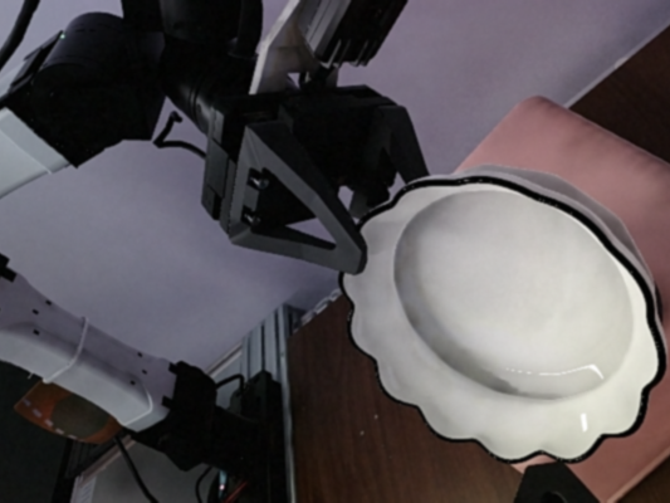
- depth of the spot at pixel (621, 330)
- 27.1 cm.
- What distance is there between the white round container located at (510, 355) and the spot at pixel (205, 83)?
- 22.1 cm.
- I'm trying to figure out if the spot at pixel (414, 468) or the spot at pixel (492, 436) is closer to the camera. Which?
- The spot at pixel (492, 436).
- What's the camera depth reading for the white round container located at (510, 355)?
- 31.0 cm.
